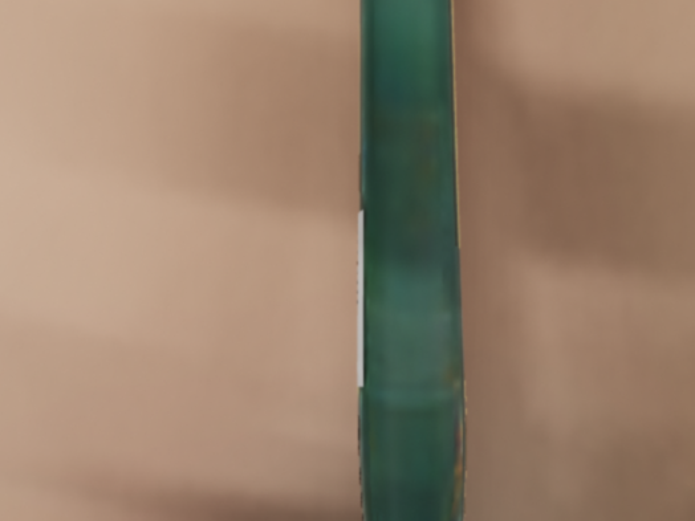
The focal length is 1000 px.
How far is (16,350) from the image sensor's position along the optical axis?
0.215 m

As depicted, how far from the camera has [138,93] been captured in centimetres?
21.1

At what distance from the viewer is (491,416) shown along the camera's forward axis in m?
0.207

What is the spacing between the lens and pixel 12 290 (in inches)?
8.44

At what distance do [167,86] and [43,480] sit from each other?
0.086 meters

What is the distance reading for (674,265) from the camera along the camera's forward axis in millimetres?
203

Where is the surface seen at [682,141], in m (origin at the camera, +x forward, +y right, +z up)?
(0.202, 0.069, 0.025)

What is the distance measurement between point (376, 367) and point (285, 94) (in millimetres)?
71

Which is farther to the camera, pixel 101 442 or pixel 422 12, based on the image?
pixel 101 442

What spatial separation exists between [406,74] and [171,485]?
0.103 metres

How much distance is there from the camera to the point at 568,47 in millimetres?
203

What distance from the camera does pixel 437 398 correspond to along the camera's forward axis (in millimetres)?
160

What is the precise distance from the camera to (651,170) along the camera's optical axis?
20.2cm

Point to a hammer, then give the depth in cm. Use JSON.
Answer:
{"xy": [415, 98], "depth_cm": 16.3}

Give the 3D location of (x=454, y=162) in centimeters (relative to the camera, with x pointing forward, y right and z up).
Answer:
(16.7, 1.8, 1.6)

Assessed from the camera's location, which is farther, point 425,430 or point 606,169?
point 606,169

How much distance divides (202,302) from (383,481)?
2.71 inches
